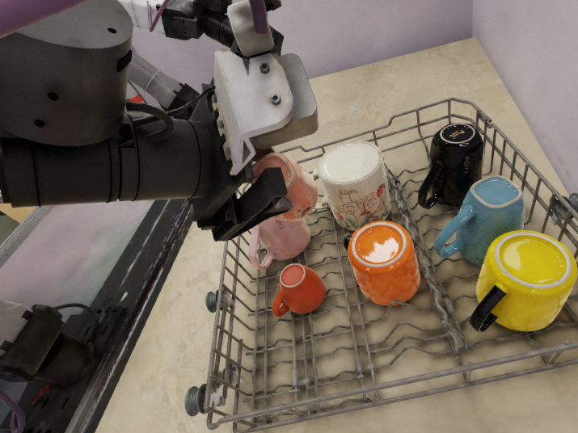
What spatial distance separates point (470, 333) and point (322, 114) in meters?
0.640

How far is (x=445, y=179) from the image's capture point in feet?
1.469

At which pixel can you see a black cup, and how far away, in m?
[445,178], 0.447 m

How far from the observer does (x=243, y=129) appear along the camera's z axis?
0.168 metres

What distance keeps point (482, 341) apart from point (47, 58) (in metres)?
0.430

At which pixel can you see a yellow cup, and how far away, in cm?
(529, 278), 29.5 cm

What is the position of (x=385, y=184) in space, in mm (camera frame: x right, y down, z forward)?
(152, -51, 477)

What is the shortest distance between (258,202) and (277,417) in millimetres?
297

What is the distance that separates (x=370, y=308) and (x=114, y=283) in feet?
1.710

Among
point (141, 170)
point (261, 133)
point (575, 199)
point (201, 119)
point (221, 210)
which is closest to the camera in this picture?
point (261, 133)

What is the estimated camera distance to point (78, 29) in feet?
0.441

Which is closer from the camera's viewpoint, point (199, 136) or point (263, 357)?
point (199, 136)

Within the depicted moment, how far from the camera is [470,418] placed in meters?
0.320

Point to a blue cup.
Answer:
[478,219]

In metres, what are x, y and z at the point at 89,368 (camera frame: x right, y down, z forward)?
(-0.309, 0.239, 0.548)

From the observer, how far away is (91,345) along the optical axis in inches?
22.45

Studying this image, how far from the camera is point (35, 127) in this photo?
0.153 metres

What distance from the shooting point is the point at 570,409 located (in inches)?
11.39

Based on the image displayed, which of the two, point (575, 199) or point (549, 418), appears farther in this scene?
point (575, 199)

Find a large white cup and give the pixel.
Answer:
[341, 174]

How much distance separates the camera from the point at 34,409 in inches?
21.61

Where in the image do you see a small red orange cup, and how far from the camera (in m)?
[297, 296], 0.438 m
